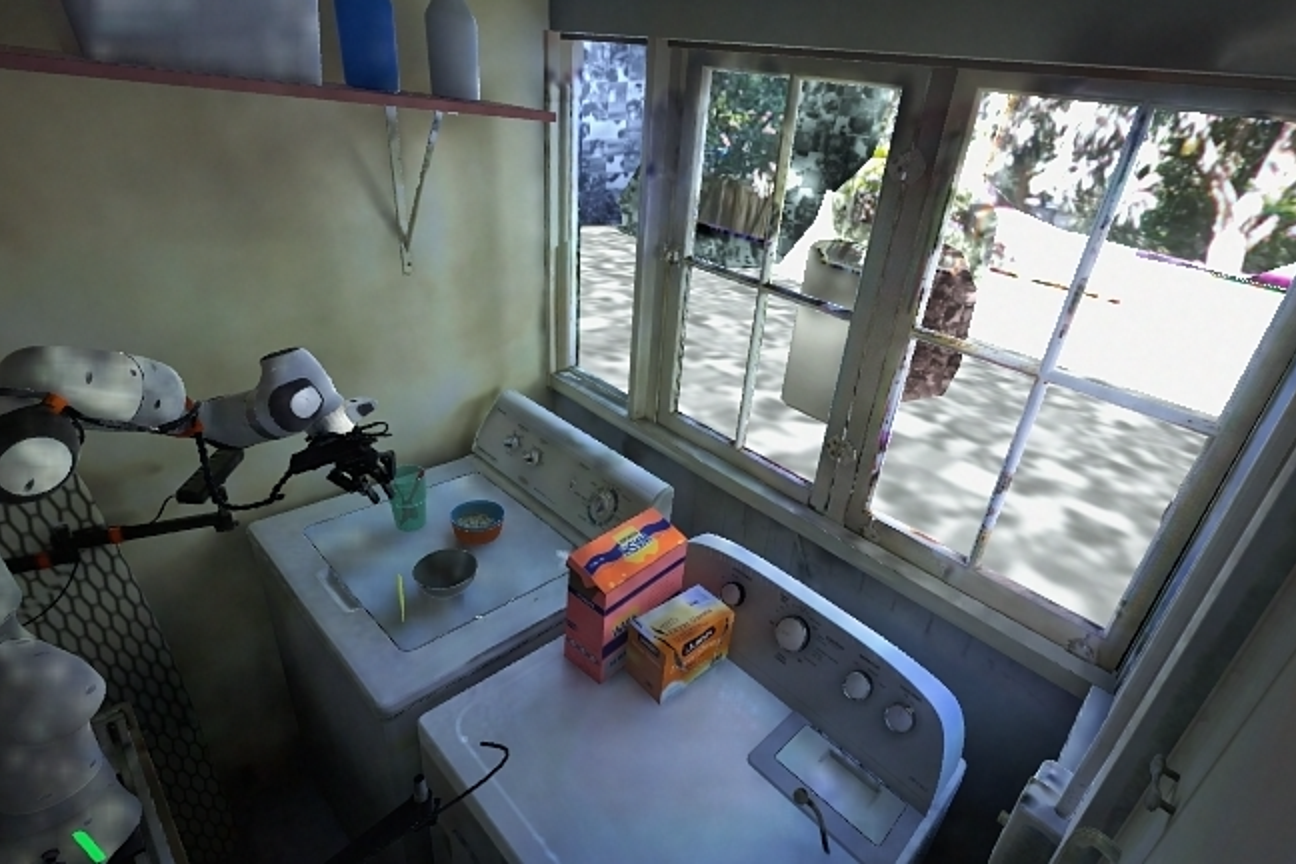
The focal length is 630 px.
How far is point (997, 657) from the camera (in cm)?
124.8
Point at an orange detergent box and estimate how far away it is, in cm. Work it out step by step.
Position in the image: (637, 587)
Opposite edges: (564, 651), (665, 519)
Size in the image = sqrt((665 - 564)^2 + (651 - 519)^2) = 166 px
Real size ≈ 31.6 cm
Distance from the camera = focal length * real size / size in the image = 630 * 31.6 / 166 = 119.9 cm
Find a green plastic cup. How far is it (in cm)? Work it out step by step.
Position in the image: (409, 515)
Opposite edges: (405, 531), (410, 464)
Size in the image = sqrt((410 - 405)^2 + (531 - 464)^2) = 67 px
Real size ≈ 15.7 cm
Distance from the camera = focal length * real size / size in the image = 630 * 15.7 / 67 = 147.6 cm
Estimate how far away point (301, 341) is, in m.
1.435
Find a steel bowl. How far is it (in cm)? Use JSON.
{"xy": [453, 565], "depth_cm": 136.2}
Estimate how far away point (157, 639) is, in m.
1.358
